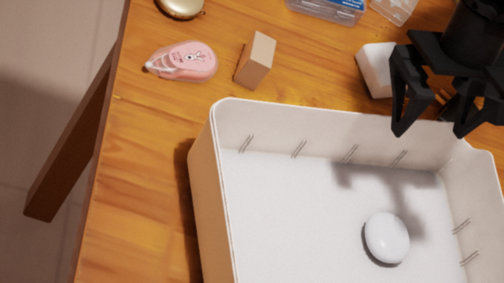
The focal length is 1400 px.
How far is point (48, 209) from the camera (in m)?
2.065
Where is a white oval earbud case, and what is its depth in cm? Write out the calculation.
Location: (386, 228)
Edge pixels: (365, 237), (408, 237)
Size in pixels = 408 − 365 = 43 px
True size ≈ 4.6 cm
Distance from the camera = focal length × true size / size in pixels = 1400 × 4.6 / 43 = 149.8 cm
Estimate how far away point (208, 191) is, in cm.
133.1
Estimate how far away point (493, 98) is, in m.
1.274
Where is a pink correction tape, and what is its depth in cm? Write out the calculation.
Location: (190, 65)
Edge pixels: (150, 55), (218, 64)
Size in pixels = √((218 − 150)² + (64 − 55)²) = 69 px
True size ≈ 7.4 cm
Distance from the camera = focal length × true size / size in pixels = 1400 × 7.4 / 69 = 150.1 cm
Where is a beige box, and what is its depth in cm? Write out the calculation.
Location: (255, 65)
Edge pixels: (247, 88), (265, 34)
Size in pixels = √((265 − 247)² + (88 − 34)²) = 57 px
True size ≈ 6.2 cm
Distance from the camera = focal length × true size / size in pixels = 1400 × 6.2 / 57 = 152.3 cm
